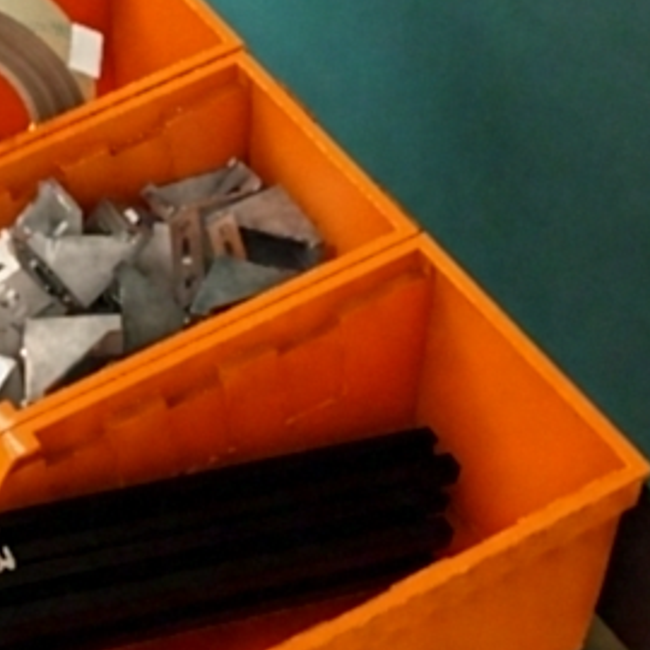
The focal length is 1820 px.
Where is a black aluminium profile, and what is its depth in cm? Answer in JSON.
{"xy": [186, 593], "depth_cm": 49.8}
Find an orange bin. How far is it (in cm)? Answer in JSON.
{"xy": [184, 143], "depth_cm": 60.4}
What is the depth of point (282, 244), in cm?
60.7
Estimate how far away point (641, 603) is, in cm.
49.4
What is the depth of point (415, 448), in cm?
56.3
